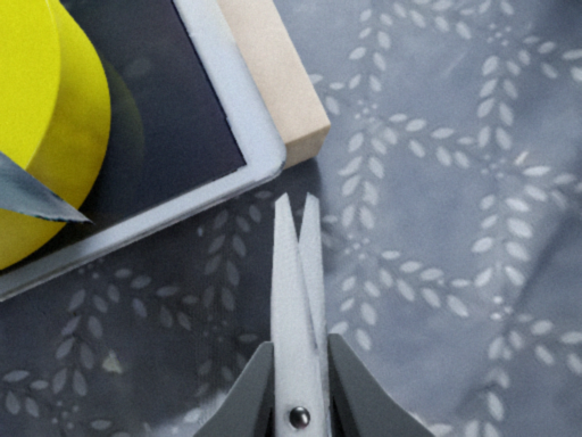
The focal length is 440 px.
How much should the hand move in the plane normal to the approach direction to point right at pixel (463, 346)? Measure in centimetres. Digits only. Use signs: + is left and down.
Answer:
(-8.2, +6.9)
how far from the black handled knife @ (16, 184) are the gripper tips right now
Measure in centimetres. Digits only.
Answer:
10.4
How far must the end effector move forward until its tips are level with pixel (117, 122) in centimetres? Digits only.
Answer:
10.3
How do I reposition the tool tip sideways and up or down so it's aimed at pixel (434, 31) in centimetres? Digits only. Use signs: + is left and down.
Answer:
(-7.8, -6.8)
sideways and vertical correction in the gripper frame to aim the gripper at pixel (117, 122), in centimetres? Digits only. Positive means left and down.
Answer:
(+7.8, -3.5)
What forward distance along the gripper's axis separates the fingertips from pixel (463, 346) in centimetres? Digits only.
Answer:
8.0
